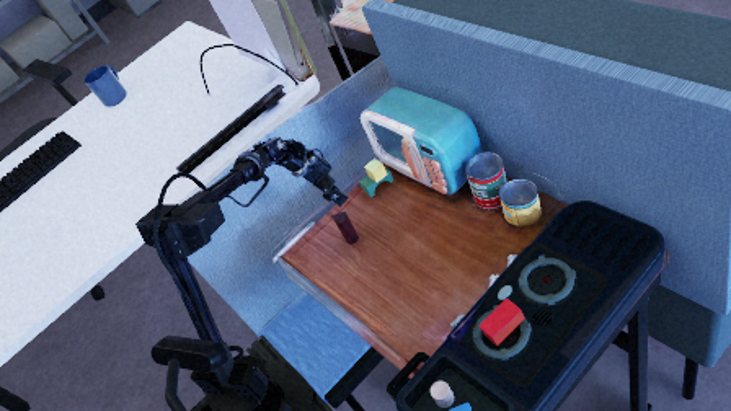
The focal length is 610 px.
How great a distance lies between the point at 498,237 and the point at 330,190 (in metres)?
0.31

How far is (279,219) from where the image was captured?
54.27 inches

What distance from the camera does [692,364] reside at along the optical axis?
1.31 m

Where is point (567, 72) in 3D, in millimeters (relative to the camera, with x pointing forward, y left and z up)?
(852, -281, 185)

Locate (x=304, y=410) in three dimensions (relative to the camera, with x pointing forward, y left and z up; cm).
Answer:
(94.9, 9.6, -32.1)

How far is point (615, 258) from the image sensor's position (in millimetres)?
926

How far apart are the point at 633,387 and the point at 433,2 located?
892mm

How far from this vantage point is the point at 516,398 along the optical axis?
2.740ft

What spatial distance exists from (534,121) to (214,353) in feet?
2.05

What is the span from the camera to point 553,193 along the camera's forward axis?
1.09 metres

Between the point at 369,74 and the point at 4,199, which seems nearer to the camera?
the point at 369,74

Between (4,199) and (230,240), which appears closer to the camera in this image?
(230,240)

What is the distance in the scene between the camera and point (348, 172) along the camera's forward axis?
144.5 cm

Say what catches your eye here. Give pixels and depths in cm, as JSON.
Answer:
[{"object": "blue mug", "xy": [101, 85], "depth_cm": 175.5}, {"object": "long red block", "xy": [496, 331], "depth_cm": 87.5}, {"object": "computer keyboard", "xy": [44, 159], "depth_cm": 170.2}, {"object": "black toy stove", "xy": [573, 287], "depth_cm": 91.8}]

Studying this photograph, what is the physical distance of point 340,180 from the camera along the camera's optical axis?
1.44m

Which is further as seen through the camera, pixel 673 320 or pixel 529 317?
pixel 673 320

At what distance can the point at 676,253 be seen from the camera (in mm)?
953

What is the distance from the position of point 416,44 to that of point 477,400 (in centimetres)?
60.9
